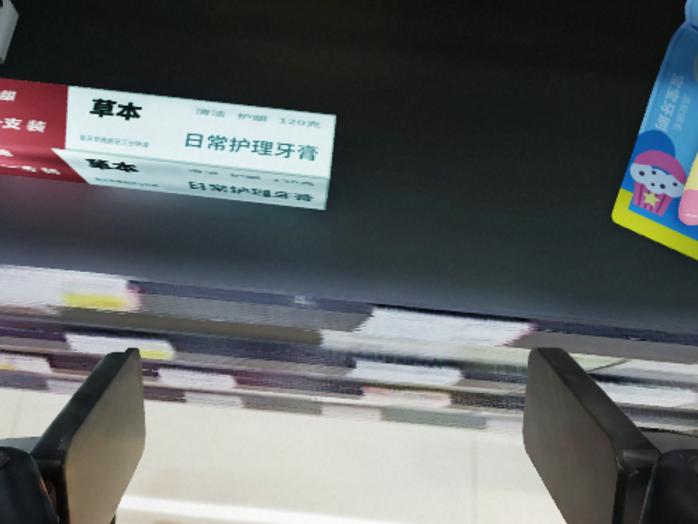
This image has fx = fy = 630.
**Question:** What's the camera-distance offset of point x=277, y=127 beyond point x=28, y=507? Report lengths in cm. Just the number.
**Answer:** 28.5

**Question:** What's the camera-distance offset of point x=201, y=186 beyond point x=550, y=354? Report lengths in cm. Just the number.
**Answer:** 25.3

**Question:** What's the camera-distance offset of the red white toothpaste box seen at x=28, y=140 beyond point x=128, y=383? Report lengths in cm. Just the number.
**Answer:** 22.6

**Question:** How far back from the lens is point x=116, y=502? Report lengths in cm. Just the number.
**Answer:** 10.4

**Question:** For this image, determine the depth of point x=94, y=482. Report lengths in cm. Just the number.
**Answer:** 9.4

**Question:** Compute the norm of the vector from point x=28, y=507 to point x=277, y=127. Report lengths in cm. Just the number.
**Answer:** 30.3

